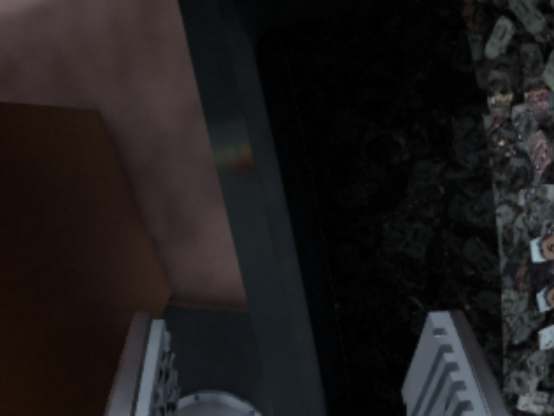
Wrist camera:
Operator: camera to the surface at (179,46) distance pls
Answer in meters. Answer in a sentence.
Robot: The depth of the surface at (179,46) is 0.757 meters.
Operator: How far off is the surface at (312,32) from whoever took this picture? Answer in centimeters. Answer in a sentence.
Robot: Along the camera's viewing axis, the surface at (312,32) is 38.7 centimeters out.
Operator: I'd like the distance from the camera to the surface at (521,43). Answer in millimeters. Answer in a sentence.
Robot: Along the camera's viewing axis, the surface at (521,43) is 295 millimeters out.
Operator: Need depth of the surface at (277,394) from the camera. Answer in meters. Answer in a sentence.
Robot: From the viewpoint of this photo, the surface at (277,394) is 0.225 meters away.
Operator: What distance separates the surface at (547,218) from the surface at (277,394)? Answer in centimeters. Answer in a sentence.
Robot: The estimated distance from the surface at (277,394) to the surface at (547,218) is 22.9 centimeters.
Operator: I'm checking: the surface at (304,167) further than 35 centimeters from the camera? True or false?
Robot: true
